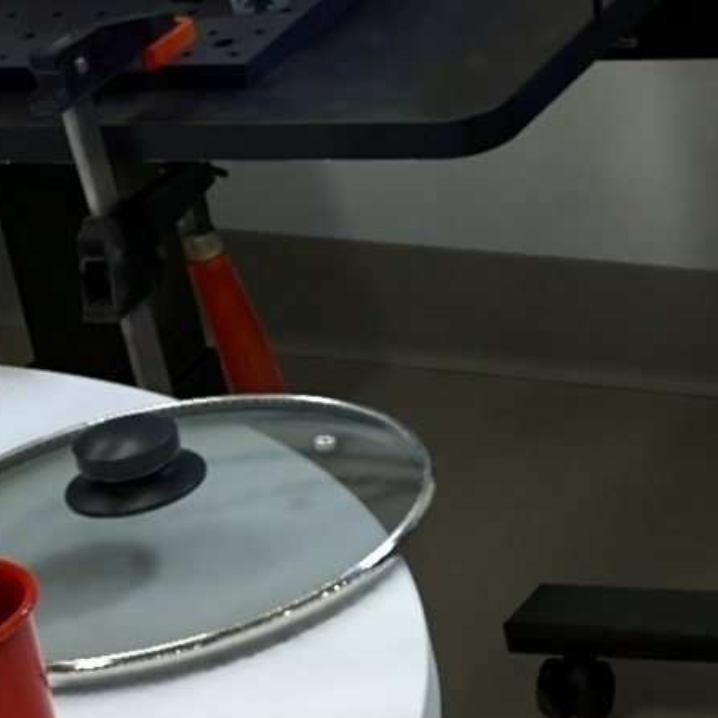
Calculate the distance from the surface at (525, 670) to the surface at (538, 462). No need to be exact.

Approx. 0.3 m

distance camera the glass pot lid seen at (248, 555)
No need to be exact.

Approx. 2.3 m

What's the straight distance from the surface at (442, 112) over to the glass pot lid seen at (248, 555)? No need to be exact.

Approx. 0.3 m

